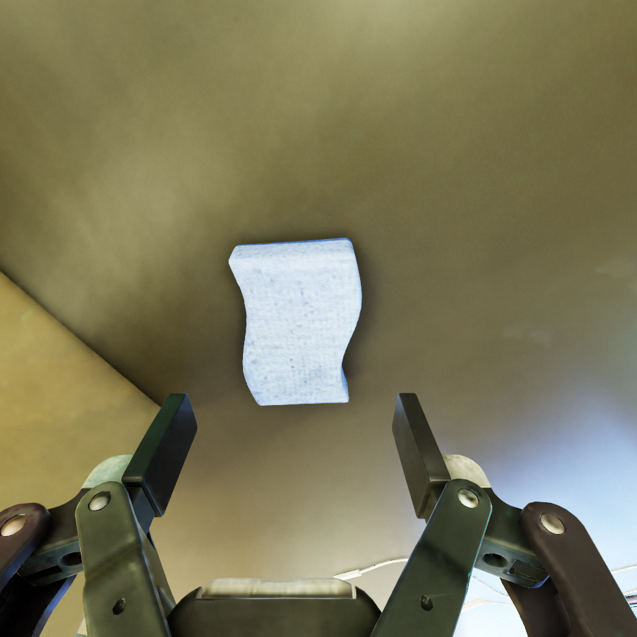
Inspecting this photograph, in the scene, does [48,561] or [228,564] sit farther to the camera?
[228,564]

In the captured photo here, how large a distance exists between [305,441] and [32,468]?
0.603ft

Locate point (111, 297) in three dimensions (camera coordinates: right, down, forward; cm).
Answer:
(-12.6, -1.2, 19.1)

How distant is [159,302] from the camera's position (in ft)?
0.63

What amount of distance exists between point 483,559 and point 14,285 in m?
0.26

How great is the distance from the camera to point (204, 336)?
0.21 meters

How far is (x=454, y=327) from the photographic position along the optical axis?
20.7 centimetres

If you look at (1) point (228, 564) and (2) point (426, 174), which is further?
(1) point (228, 564)

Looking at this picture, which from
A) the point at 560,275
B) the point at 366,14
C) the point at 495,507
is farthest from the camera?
the point at 560,275

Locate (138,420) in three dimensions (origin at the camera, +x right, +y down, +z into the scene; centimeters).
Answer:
(-13.1, 7.4, 22.5)

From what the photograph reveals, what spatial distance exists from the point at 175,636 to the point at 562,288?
232 millimetres

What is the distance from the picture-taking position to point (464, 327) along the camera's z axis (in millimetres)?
207

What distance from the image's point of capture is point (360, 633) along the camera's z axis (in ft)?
0.21

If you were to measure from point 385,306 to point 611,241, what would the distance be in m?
0.12

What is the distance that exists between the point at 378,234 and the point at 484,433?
210 mm

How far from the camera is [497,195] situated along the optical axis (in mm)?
160

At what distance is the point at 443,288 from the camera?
19.0cm

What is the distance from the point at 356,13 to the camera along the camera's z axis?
0.397 ft

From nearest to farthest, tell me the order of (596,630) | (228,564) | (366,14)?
(596,630) < (366,14) < (228,564)

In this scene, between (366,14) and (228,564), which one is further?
(228,564)

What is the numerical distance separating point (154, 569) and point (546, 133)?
213 mm

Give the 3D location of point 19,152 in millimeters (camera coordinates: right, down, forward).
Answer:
(-138, -76, 146)

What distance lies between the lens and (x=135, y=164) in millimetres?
149
